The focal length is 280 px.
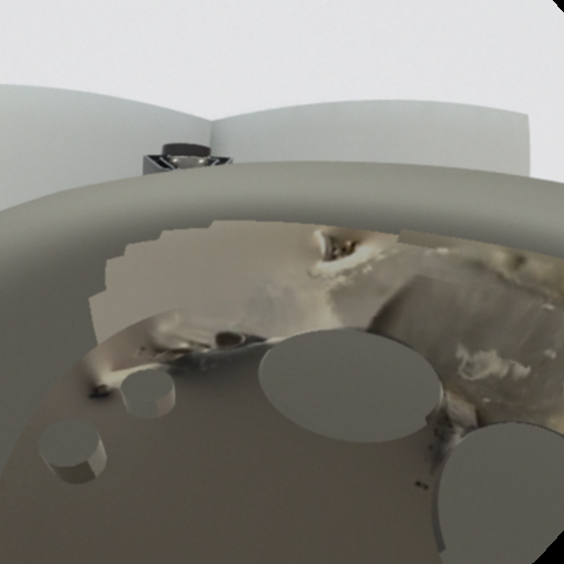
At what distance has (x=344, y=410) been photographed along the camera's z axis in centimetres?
10.1

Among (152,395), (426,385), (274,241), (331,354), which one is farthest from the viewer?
(274,241)

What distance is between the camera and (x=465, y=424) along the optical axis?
8.9 cm

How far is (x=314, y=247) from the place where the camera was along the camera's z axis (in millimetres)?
174

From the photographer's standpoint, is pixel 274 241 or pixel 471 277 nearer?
pixel 471 277

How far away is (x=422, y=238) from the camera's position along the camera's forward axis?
130 mm

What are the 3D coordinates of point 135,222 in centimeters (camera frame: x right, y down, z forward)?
(-5.7, -2.3, 9.6)

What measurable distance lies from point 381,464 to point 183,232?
139 millimetres

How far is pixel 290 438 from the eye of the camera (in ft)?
0.292

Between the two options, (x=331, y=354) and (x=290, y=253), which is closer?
(x=331, y=354)

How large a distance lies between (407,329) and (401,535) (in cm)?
12.4

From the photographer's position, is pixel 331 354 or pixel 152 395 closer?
pixel 152 395

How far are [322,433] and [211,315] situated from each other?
108 millimetres

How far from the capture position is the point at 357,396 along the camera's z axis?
0.360 ft

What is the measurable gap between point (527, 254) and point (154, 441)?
0.541ft

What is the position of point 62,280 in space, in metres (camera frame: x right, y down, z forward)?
(-0.081, 0.000, 0.080)

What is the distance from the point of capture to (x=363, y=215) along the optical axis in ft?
0.411

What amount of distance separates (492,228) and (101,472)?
159 mm

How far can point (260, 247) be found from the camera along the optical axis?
0.175 metres

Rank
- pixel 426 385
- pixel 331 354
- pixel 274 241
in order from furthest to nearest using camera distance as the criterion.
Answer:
pixel 274 241
pixel 331 354
pixel 426 385

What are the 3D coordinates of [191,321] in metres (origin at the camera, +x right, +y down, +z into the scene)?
(-0.056, 0.025, 0.164)

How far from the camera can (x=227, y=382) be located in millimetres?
117
